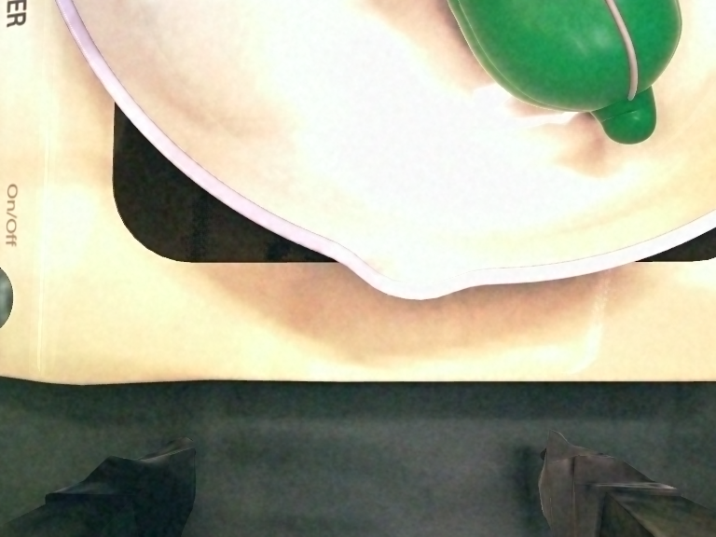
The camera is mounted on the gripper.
The distance from the camera to the point at x=642, y=433 is 15.6 centimeters.
The distance from the camera to the point at x=38, y=17 is 12.7 centimeters.
The distance from the camera to the point at x=652, y=295 is 12.4 centimeters.
The distance from the camera to the point at x=474, y=479 is 15.6 centimeters.
The distance from the camera to the point at x=586, y=50 is 9.6 centimeters.
